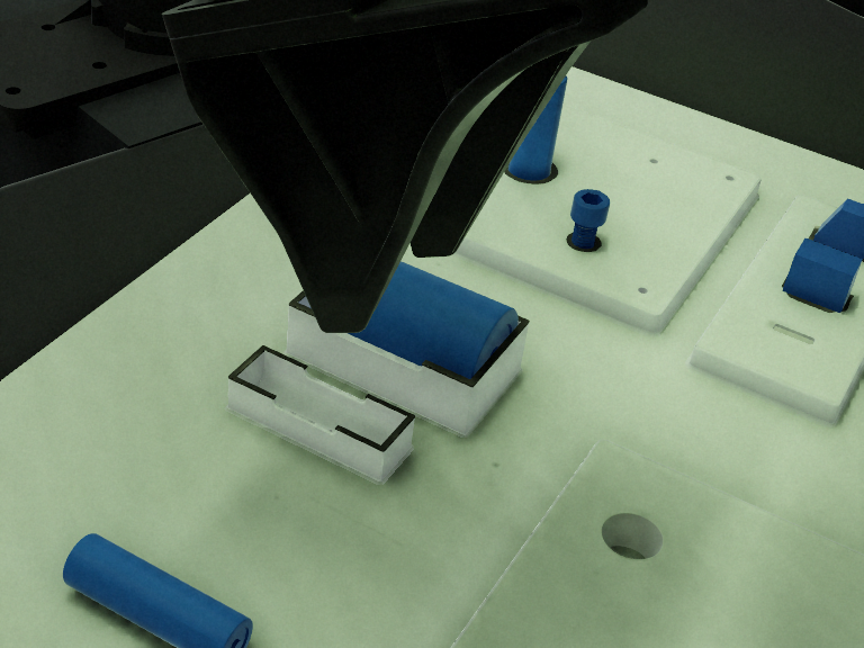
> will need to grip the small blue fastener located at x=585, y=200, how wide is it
1.2 cm
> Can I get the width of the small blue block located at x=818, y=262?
2.2 cm
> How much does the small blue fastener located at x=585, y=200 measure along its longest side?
2.1 cm
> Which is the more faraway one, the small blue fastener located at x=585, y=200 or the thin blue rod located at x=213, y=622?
the small blue fastener
